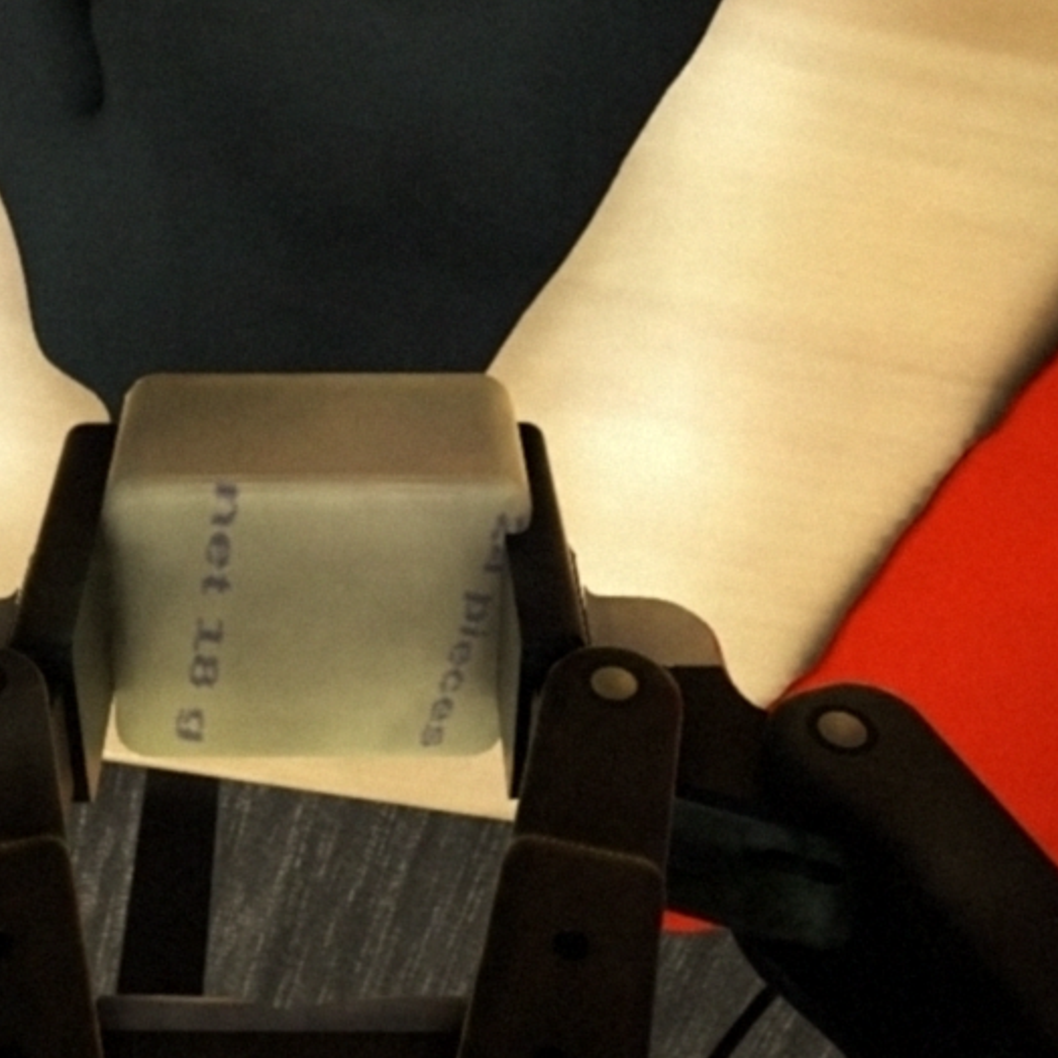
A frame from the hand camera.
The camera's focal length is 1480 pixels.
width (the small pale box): 1.6 inches.
